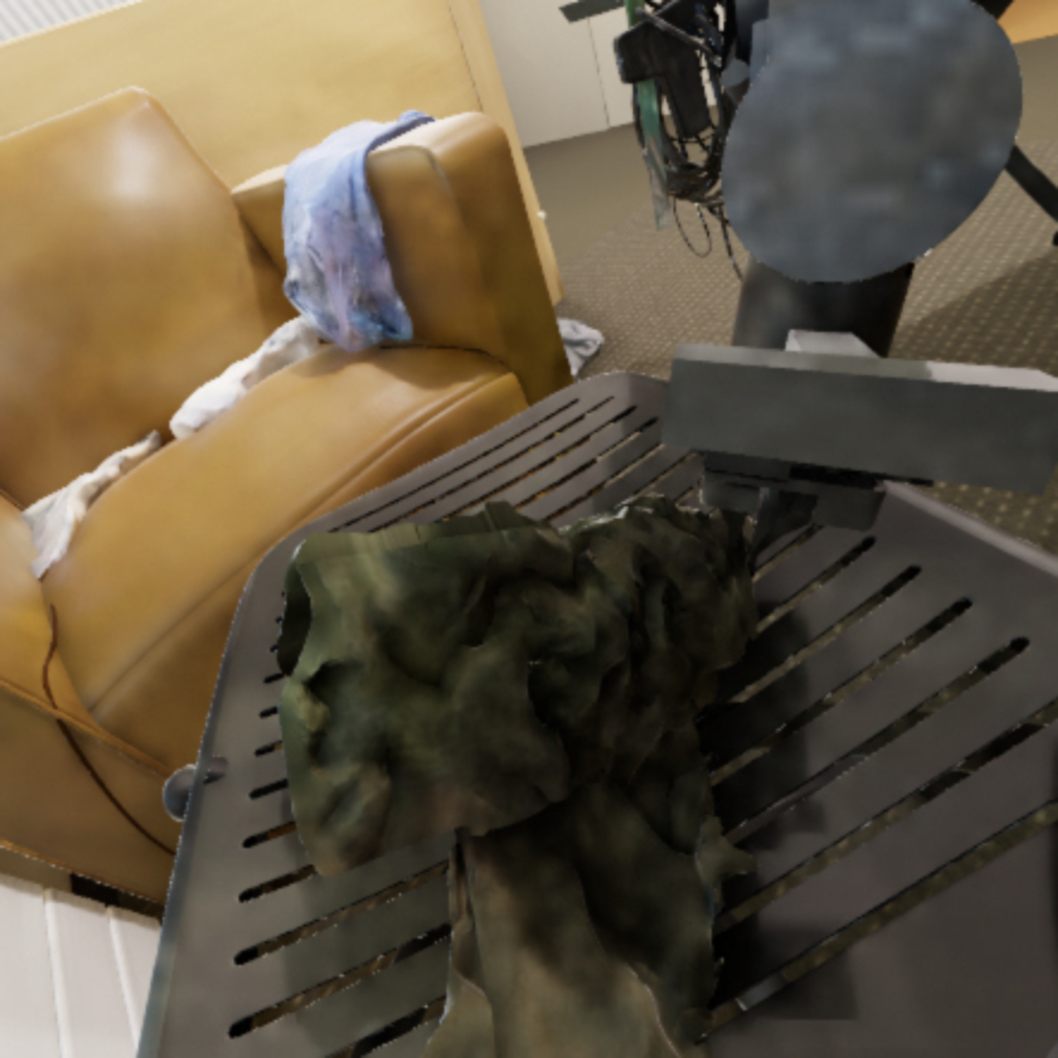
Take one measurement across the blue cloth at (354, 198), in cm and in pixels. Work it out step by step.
Actual size ~ 29.3 cm
Edges: (338, 343), (363, 121)
Size in pixels = sqrt((363 - 338)**2 + (343 - 121)**2) = 223 px
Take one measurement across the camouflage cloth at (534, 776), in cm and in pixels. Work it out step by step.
Actual size ~ 18.6 cm
Edges: (286, 776), (711, 776)
Size in pixels = 711 - 286 = 425 px
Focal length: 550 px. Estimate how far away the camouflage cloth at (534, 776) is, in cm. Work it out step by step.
Depth = focal length * actual size / size in pixels = 550 * 18.6 / 425 = 24.1 cm
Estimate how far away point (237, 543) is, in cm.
54.7
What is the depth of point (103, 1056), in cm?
42.7
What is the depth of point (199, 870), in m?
0.291
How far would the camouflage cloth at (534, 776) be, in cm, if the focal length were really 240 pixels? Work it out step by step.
Depth = focal length * actual size / size in pixels = 240 * 18.6 / 425 = 10.5 cm
